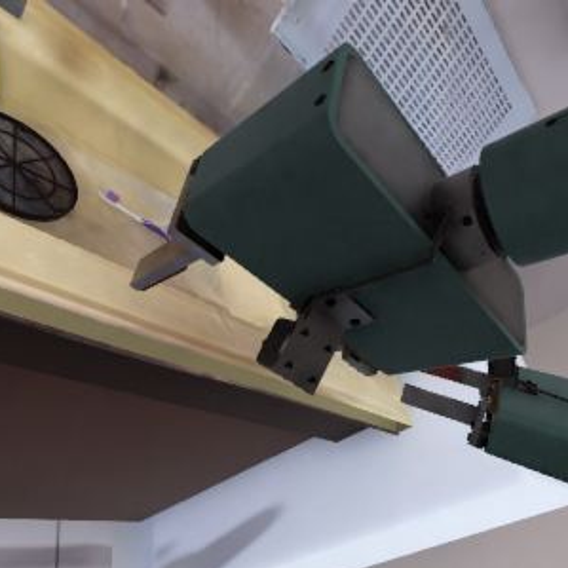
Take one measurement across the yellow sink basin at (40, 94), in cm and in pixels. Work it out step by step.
Real size ≈ 8.5 cm
Opposite edges: (78, 144), (110, 98)
Size in pixels = √((110 - 78)² + (144 - 98)²) = 56 px
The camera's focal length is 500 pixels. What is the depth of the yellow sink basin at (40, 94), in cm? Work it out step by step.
Distance = focal length × real size / size in pixels = 500 × 8.5 / 56 = 75.9 cm
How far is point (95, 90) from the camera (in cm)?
73.8
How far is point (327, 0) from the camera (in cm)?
71.9
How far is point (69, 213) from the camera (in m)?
0.703
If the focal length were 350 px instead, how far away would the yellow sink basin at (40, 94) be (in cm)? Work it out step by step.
Distance = focal length × real size / size in pixels = 350 × 8.5 / 56 = 53.1 cm
